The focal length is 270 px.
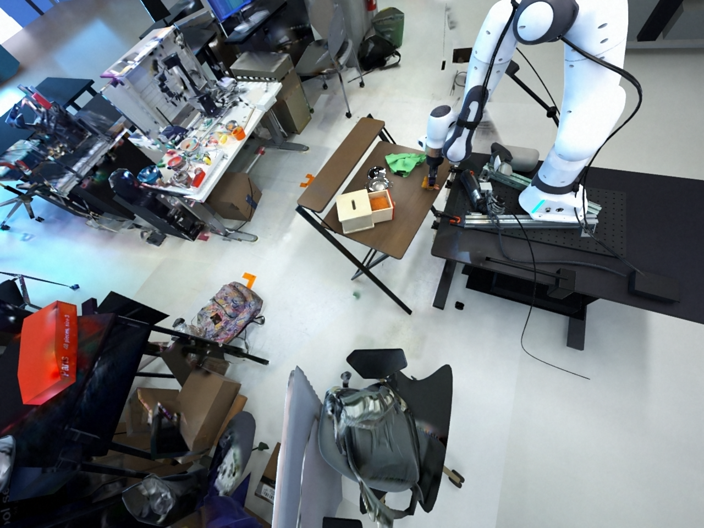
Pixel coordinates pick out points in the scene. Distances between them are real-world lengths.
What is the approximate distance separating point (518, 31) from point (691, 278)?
3.264ft

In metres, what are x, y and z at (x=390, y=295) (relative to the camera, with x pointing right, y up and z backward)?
(0.233, -0.189, -1.616)

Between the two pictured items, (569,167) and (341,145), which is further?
(341,145)

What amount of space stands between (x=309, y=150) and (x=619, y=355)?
2759mm

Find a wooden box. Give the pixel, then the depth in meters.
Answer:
[355, 210], 1.184 meters

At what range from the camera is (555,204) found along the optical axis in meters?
0.950

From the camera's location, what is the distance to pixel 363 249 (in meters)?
2.040

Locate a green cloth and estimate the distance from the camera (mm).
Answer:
[405, 161], 1339 mm

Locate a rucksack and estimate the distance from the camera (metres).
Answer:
(375, 450), 0.825 metres

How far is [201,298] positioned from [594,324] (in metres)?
2.680

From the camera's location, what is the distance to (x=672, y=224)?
978 mm

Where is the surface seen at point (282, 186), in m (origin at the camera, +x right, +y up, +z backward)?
(-0.652, 0.736, -2.509)

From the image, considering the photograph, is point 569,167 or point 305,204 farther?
point 305,204

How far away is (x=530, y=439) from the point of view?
136.3 centimetres

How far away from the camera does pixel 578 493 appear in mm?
1246

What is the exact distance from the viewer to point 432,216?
2045mm

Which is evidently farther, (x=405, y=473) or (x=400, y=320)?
(x=400, y=320)

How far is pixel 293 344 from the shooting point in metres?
1.826

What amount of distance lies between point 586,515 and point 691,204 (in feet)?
4.595

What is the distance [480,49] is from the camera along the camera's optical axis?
72.4cm

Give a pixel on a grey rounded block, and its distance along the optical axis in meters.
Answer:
(529, 156), 1.133 meters
